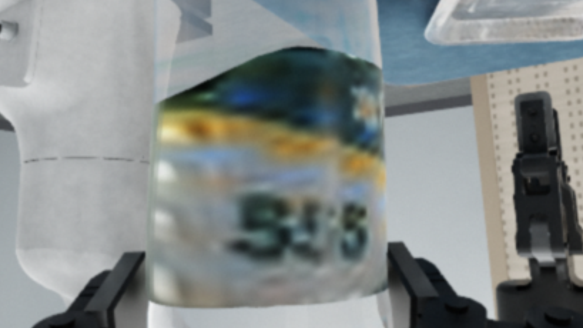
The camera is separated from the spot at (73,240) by 15.4 inches.
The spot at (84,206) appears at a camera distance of 15.6 inches.
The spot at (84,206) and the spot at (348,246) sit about 12.5 inches from each other.
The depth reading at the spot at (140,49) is 16.9 inches.
